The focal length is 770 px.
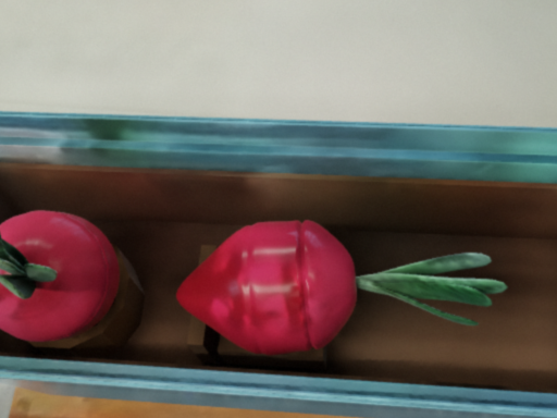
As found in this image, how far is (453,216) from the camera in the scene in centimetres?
30.2

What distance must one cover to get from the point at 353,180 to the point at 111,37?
3.458 ft

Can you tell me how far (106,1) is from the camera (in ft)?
4.261

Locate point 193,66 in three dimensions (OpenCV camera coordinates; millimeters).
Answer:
(-133, -222, 1219)

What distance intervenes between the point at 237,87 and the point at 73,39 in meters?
0.294

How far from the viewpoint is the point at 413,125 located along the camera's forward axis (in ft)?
0.882

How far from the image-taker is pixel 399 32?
1201 millimetres

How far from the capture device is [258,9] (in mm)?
1254

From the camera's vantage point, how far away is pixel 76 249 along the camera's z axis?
269 millimetres

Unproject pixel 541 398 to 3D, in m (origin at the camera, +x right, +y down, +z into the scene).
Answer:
(0.083, 0.060, 0.236)

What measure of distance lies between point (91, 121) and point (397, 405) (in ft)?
0.496

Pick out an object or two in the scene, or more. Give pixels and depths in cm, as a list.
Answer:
- red radish (78,278): 26.7 cm

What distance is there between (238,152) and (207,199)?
0.118 ft

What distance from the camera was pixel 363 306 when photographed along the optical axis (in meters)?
0.308

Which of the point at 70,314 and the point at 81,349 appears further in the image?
the point at 81,349

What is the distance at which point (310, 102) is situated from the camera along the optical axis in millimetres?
1163

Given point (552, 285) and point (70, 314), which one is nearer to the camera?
point (70, 314)
